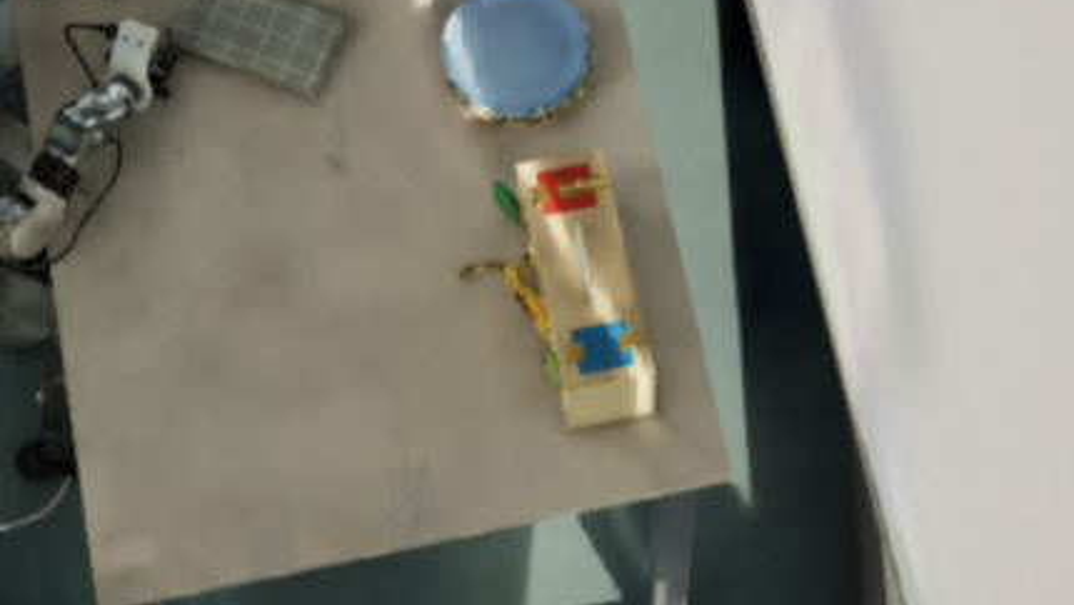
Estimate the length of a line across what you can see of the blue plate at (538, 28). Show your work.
Physical size ≈ 19.0 cm
Opposite edges: (442, 48), (588, 48)
Apparent size = 588 - 442 = 146 px
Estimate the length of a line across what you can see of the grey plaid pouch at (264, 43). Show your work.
Physical size ≈ 21.4 cm
Opposite edges: (179, 15), (327, 65)
Apparent size = sqrt((327 - 179)^2 + (65 - 15)^2) = 156 px
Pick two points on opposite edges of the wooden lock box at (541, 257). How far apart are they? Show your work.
Physical size ≈ 33.7 cm
Opposite edges: (519, 162), (582, 427)
Apparent size = sqrt((582 - 519)^2 + (427 - 162)^2) = 272 px
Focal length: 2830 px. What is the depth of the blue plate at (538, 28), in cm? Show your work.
Depth = focal length * physical size / apparent size = 2830 * 19.0 / 146 = 368.3 cm
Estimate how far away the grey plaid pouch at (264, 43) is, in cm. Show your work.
Depth = focal length * physical size / apparent size = 2830 * 21.4 / 156 = 388.2 cm
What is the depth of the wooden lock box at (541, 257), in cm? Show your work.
Depth = focal length * physical size / apparent size = 2830 * 33.7 / 272 = 350.6 cm
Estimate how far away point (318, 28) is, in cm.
372.7
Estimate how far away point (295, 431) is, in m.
3.53
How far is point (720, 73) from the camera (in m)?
4.60
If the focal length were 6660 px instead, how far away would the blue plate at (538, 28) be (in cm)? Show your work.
Depth = focal length * physical size / apparent size = 6660 * 19.0 / 146 = 866.7 cm
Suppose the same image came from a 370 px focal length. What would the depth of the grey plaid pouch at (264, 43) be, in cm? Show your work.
Depth = focal length * physical size / apparent size = 370 * 21.4 / 156 = 50.8 cm
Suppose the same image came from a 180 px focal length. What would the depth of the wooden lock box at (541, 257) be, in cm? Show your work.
Depth = focal length * physical size / apparent size = 180 * 33.7 / 272 = 22.3 cm
